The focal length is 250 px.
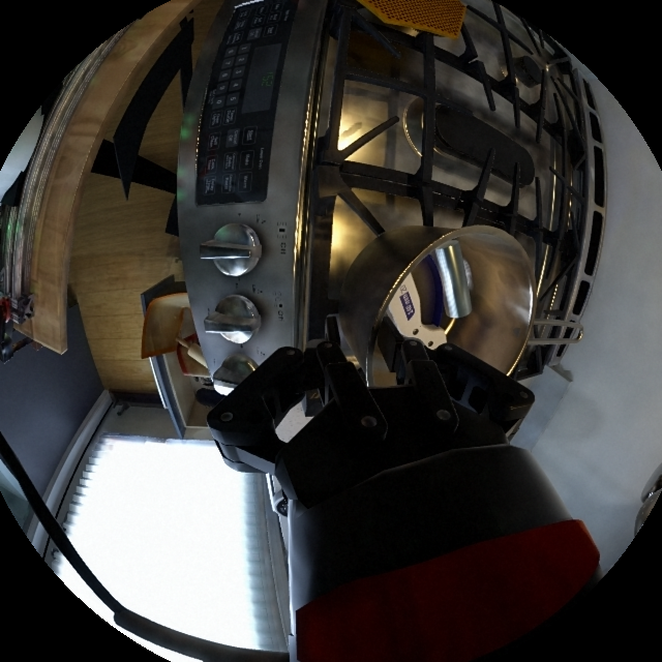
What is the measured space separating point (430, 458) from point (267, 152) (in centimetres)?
25.7

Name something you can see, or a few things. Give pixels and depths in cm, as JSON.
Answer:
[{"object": "range knob", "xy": [237, 240], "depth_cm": 20.9}, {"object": "orange edged baking mat", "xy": [162, 340], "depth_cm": 81.3}]

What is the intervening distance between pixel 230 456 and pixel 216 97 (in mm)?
318

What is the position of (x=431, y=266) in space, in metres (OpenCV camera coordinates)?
(0.102, -0.065, 0.236)

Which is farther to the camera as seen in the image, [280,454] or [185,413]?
[185,413]

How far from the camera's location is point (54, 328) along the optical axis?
8.48 inches

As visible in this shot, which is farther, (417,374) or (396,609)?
(417,374)

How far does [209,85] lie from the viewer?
0.524ft

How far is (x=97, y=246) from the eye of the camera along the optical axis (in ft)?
2.729

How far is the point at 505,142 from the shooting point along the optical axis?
0.792 feet

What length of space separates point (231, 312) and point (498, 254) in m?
0.254

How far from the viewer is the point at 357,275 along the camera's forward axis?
19.7 centimetres

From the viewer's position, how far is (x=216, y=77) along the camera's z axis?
0.155 m

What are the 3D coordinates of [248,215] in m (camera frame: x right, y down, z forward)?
(-0.078, -0.110, 0.215)

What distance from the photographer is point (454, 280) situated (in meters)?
0.227

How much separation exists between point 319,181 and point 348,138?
11.5 centimetres

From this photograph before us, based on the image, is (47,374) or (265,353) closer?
(265,353)

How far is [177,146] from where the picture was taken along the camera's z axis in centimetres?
76.8
